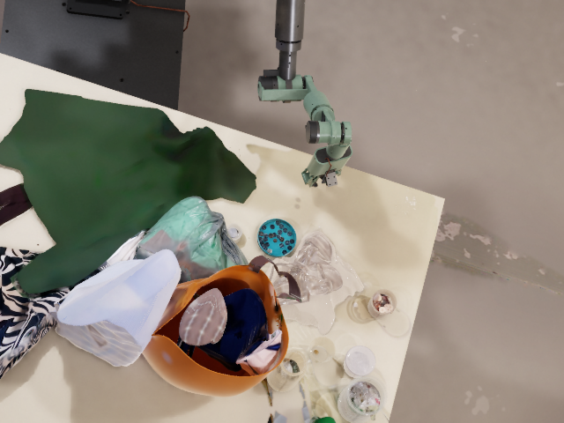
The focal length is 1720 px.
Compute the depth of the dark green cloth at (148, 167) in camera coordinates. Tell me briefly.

It's roughly 4.43m from the lens.

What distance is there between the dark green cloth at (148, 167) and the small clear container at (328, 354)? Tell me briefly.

Just about 0.67m.

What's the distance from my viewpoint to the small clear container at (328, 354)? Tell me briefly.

About 4.36m from the camera.

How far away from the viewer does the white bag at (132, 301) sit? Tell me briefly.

3.95m.

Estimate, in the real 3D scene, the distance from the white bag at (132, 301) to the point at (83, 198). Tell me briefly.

Looks like 0.51m.

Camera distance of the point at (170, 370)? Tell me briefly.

About 4.11m.

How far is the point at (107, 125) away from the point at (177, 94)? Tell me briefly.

I'd say 0.63m.

